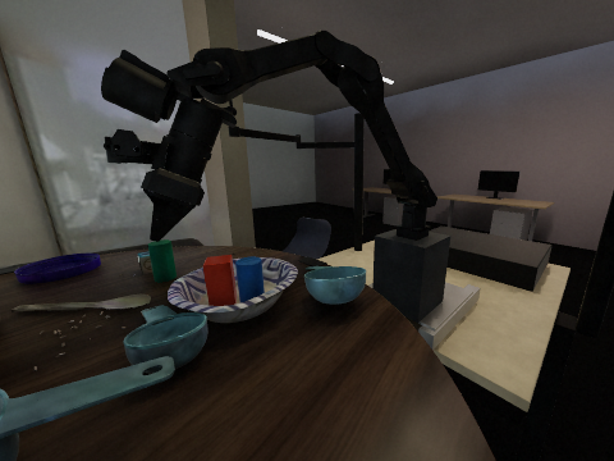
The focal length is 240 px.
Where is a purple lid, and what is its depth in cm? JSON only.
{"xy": [45, 270], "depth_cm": 41.0}
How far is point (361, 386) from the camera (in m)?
0.196
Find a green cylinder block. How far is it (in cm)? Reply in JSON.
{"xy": [159, 259], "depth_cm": 36.2}
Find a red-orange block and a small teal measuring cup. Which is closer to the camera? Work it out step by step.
Red-orange block: at (215, 282), depth ≈ 28.5 cm
Small teal measuring cup: at (187, 339), depth ≈ 20.1 cm
Depths: 20.1 < 28.5
Closer to the camera: small teal measuring cup
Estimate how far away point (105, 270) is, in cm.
41.5
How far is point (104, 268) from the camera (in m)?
0.425
